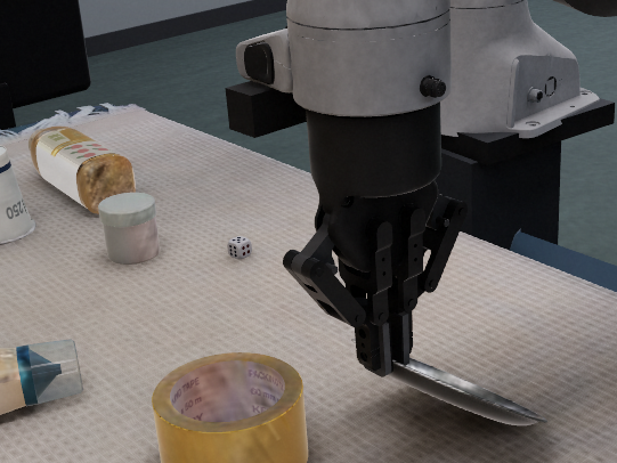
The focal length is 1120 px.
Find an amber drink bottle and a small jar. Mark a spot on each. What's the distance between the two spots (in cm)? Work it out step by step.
Amber drink bottle: at (98, 178), depth ≈ 111.9 cm
Small jar: at (147, 248), depth ≈ 102.7 cm
Gap across the image ≈ 9.8 cm
Depth gap = 111.9 - 102.7 = 9.2 cm
Distance = √(gap across the image² + depth gap²) = √(9.8² + 9.2²) = 13.4 cm
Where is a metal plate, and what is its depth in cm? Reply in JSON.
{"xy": [510, 413], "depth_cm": 68.8}
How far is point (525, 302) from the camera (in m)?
0.924
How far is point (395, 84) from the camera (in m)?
0.576
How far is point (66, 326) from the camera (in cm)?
92.6
